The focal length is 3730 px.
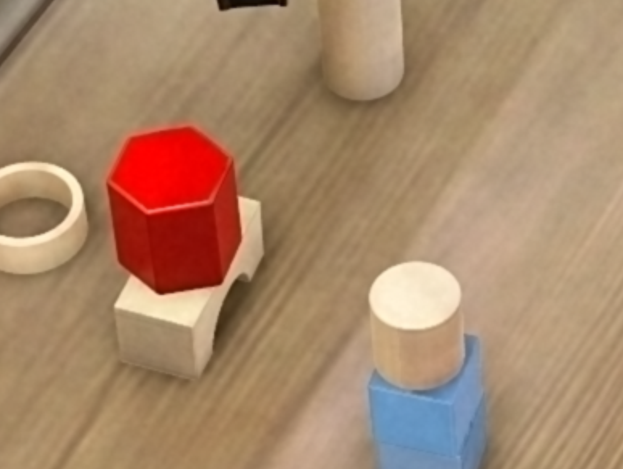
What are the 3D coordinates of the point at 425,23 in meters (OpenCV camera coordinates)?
(0.042, -0.077, 1.359)

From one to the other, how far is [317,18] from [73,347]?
0.177m

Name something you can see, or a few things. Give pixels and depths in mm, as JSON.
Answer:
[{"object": "blue cube", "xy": [420, 411], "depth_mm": 1169}, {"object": "red hexagonal block", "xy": [168, 195], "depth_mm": 1212}, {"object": "tall wooden cylinder", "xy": [367, 24], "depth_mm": 1305}, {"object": "short cylinder", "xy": [420, 358], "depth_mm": 1154}]

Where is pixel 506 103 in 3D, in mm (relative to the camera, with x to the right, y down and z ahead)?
(69, -46, 1328)

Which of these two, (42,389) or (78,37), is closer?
(42,389)

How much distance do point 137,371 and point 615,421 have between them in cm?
16.1

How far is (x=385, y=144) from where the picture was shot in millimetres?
1318

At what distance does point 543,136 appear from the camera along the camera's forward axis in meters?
1.316

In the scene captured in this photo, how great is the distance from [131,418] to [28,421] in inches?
1.35

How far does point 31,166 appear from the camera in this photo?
130.0cm

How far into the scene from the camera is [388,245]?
128.3 centimetres

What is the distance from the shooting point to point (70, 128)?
1.332 m

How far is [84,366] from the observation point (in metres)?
1.253

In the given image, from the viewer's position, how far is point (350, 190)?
4.274ft

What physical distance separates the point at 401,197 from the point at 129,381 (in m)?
0.122

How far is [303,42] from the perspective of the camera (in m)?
1.356
